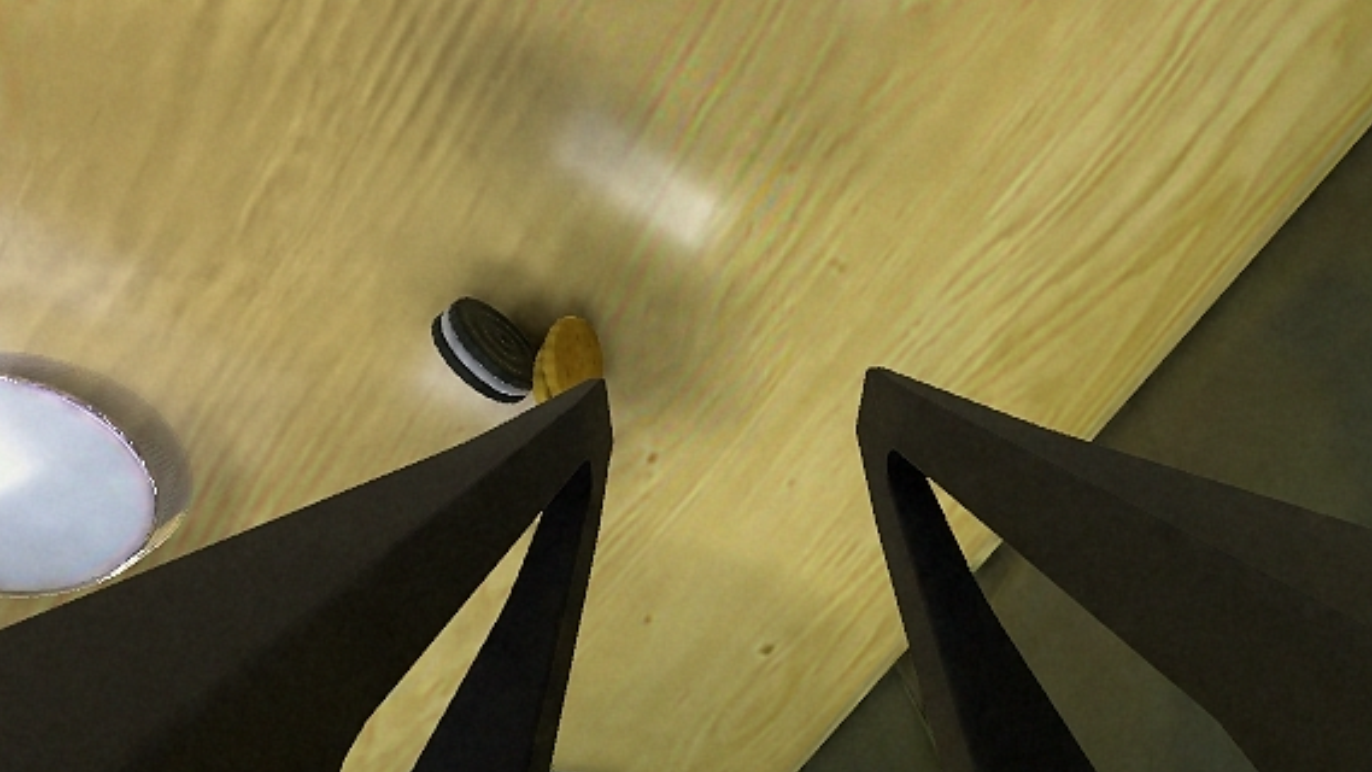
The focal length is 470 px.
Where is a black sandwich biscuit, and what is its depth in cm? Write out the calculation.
Pixel: (500, 363)
Edge pixels: (446, 311), (527, 393)
Apparent size = √((527 − 446)² + (393 − 311)²) = 115 px
True size ≈ 3.7 cm
Distance from the camera = focal length × true size ÷ apparent size = 470 × 3.7 ÷ 115 = 15.1 cm
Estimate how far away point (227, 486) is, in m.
0.181
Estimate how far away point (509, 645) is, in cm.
6.0
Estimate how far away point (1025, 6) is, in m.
0.188
